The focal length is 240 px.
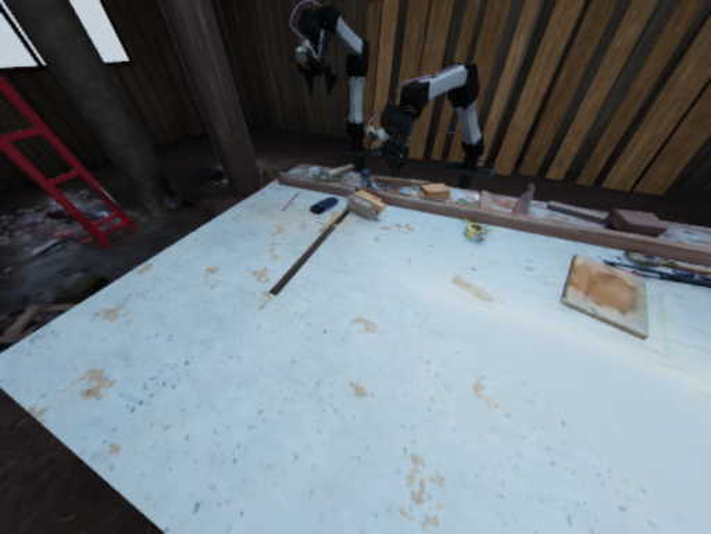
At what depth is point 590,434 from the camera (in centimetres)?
39.5

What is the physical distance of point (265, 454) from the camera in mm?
382

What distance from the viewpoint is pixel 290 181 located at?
1.07 meters

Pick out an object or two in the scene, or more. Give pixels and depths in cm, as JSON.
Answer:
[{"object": "dark wood block", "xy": [639, 224], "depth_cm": 73.8}, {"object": "wooden board", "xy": [593, 291], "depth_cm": 59.8}, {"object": "long brown wooden beam", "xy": [675, 253], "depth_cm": 68.6}]

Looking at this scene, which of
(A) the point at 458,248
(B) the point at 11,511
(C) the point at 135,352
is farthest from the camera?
(B) the point at 11,511

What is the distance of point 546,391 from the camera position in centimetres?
44.4

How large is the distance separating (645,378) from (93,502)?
172.4cm

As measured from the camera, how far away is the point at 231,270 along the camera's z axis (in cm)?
69.4

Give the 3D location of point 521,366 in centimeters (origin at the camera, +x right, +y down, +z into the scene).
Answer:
(33.0, 19.8, 47.9)

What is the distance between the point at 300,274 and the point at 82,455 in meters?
0.49

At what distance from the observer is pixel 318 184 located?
40.31 inches

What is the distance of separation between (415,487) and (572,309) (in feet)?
1.76

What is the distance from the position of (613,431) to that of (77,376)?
0.98m

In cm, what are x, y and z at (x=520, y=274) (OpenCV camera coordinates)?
(45.6, 2.1, 66.6)

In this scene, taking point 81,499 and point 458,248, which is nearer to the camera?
point 458,248

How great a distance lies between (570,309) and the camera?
22.77 inches

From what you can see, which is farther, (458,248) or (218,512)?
(458,248)

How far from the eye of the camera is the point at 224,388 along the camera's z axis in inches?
17.92
